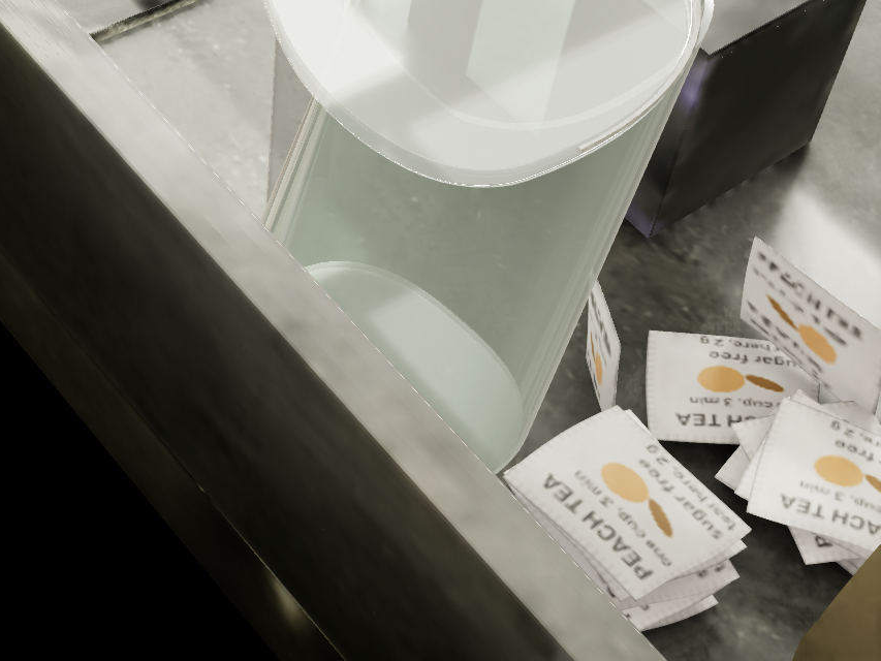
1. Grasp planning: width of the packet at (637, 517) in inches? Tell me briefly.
Approximately 2.3 in.
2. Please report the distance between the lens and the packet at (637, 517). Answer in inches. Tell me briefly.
27.8 in from the camera.
